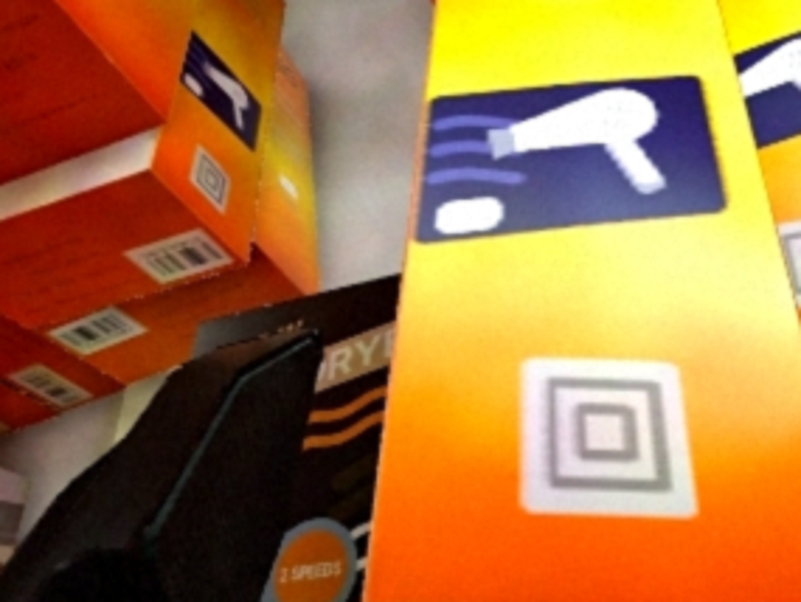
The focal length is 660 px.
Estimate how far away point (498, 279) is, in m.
0.092
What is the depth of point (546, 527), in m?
0.074
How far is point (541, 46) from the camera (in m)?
0.119
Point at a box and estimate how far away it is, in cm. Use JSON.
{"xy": [133, 201], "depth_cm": 23.4}
